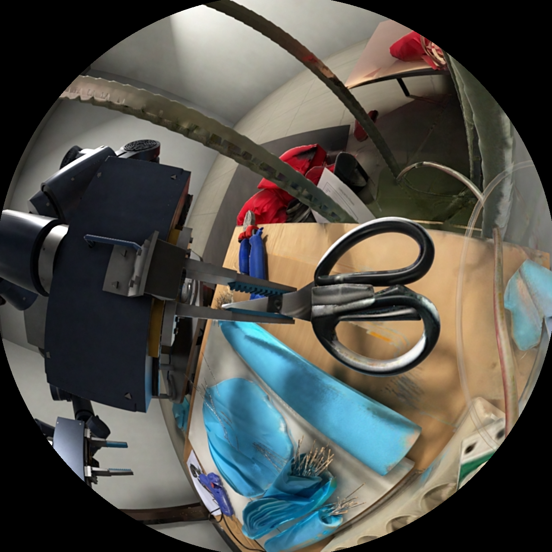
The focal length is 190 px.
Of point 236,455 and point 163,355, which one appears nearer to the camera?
point 236,455

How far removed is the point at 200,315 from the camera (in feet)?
0.355

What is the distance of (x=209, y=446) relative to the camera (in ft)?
0.766

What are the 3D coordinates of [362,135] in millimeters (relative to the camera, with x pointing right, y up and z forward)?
(284, 458, 473)

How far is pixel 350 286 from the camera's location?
3.85 inches

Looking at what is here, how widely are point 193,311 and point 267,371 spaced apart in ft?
0.355

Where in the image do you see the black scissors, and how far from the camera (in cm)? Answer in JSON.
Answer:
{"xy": [330, 306], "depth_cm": 10.5}

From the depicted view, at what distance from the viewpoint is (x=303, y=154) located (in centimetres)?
54.8

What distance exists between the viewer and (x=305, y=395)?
0.136 m

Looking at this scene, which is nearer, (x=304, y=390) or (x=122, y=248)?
(x=122, y=248)

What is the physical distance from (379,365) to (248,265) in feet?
0.866

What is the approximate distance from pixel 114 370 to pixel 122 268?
0.057m

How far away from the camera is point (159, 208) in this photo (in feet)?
0.331

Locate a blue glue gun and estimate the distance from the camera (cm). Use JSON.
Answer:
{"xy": [210, 480], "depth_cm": 21.8}

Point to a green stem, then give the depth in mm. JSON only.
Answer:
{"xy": [169, 114], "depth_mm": 96}

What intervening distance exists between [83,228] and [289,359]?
19.6 cm

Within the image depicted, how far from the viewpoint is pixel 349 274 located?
0.333ft

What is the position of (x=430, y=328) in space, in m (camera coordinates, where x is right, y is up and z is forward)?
(0.066, -0.022, 0.062)

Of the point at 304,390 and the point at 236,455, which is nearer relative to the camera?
the point at 304,390

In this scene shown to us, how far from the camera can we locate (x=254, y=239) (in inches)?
11.73

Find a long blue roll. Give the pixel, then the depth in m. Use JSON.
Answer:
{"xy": [364, 422], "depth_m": 0.096}
